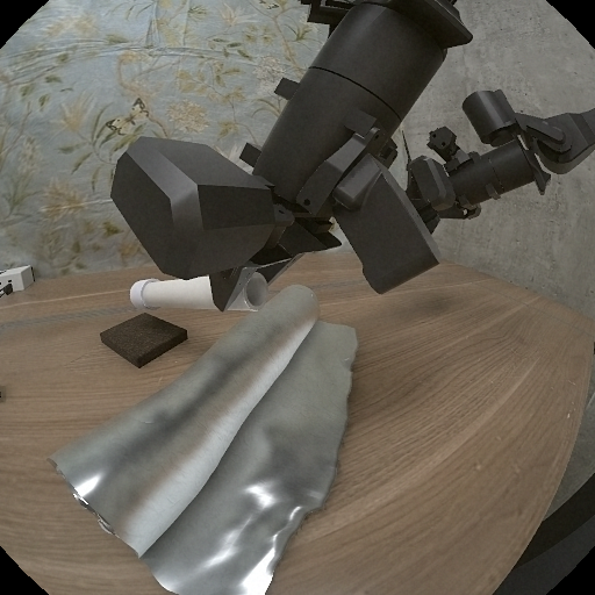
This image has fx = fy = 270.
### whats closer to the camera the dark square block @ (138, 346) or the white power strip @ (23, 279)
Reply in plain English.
Looks like the dark square block.

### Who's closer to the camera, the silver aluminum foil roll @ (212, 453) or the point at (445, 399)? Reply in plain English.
The silver aluminum foil roll @ (212, 453).

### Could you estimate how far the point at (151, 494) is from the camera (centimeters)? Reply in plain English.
Roughly 8.7 cm from the viewpoint.

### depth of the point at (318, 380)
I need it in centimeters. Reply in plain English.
Close to 23.1 cm.

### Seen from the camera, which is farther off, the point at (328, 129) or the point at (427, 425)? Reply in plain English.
I'd go with the point at (427, 425).

